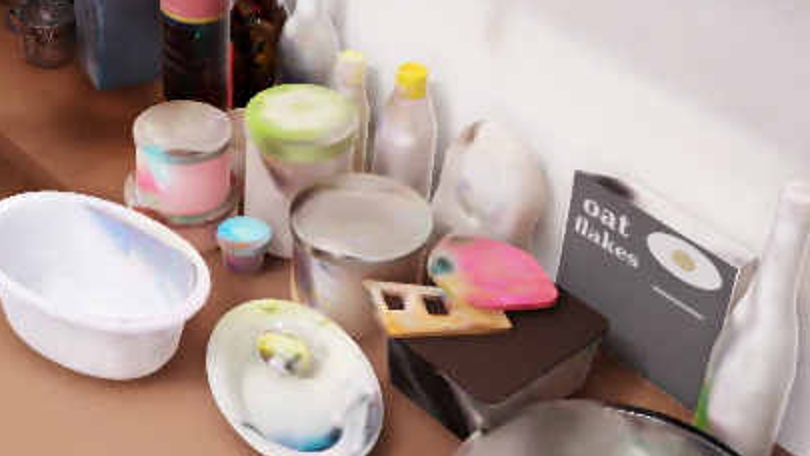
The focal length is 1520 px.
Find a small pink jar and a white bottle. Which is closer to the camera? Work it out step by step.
Small pink jar: pixel (189, 199), depth ≈ 151.0 cm
White bottle: pixel (747, 361), depth ≈ 126.1 cm
Depths: 126.1 < 151.0
Answer: white bottle
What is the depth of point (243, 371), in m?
1.40
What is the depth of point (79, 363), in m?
1.37
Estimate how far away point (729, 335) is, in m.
1.27
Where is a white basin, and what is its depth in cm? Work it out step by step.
Location: (117, 311)
Edge pixels: (43, 355), (117, 206)
Span in pixels = √((117 − 43)² + (355 − 206)²) = 166 px
Actual span ≈ 15.7 cm
Depth = focal length × actual span ÷ span in pixels = 1520 × 15.7 ÷ 166 = 143.8 cm
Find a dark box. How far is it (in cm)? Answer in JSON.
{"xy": [421, 387], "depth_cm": 135.4}
